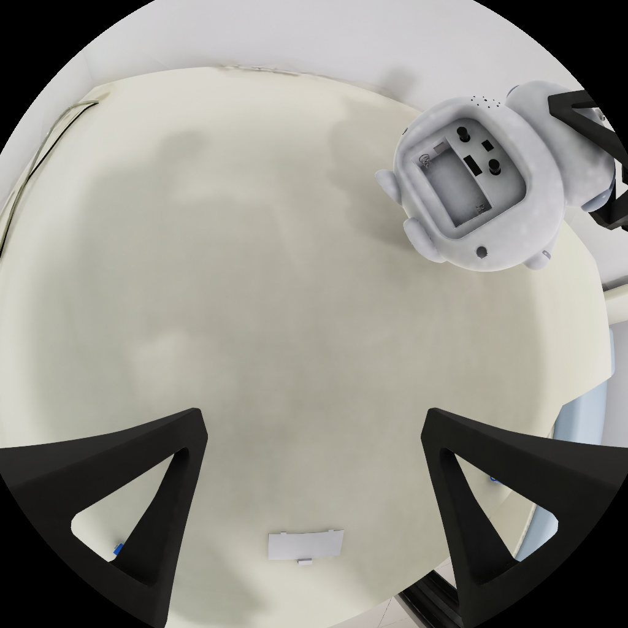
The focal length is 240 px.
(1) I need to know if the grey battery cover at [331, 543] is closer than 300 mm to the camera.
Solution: Yes.
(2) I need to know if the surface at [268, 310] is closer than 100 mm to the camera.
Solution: No.
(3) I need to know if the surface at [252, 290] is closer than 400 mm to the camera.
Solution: Yes.
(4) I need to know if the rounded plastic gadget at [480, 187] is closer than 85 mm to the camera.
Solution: No.
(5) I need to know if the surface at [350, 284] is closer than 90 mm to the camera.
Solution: No.
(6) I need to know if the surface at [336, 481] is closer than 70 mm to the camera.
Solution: No.
